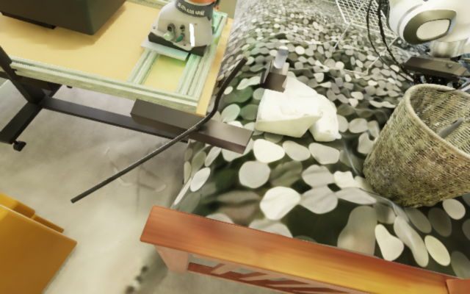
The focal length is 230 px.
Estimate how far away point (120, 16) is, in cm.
94.3
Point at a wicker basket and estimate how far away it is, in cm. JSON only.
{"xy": [405, 193], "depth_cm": 59.9}
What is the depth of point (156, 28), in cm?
83.3
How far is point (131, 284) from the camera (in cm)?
109.2
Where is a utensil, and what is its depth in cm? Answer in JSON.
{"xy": [444, 132], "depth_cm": 60.0}
